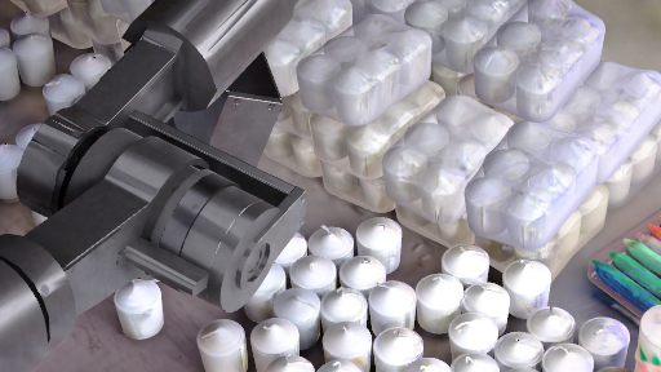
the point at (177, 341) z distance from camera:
4.2 feet.
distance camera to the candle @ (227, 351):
4.0 feet.
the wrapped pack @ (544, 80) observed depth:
4.2 feet.
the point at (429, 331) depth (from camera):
4.1 feet.
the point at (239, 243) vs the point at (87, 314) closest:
The point at (239, 243).
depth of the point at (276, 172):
4.6 feet.
